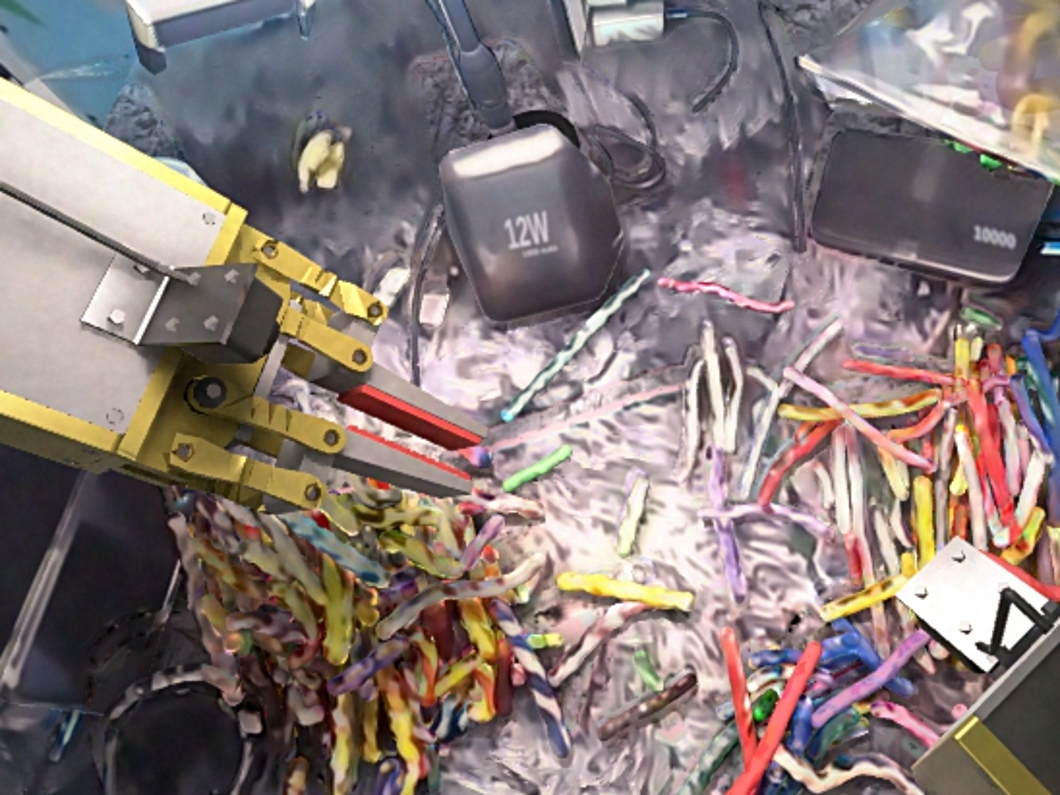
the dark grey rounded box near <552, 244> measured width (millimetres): 95
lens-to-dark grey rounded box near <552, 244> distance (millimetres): 487
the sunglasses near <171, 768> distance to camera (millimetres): 401
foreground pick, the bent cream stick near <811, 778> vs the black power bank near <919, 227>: bent cream stick
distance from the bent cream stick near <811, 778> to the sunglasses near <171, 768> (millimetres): 282
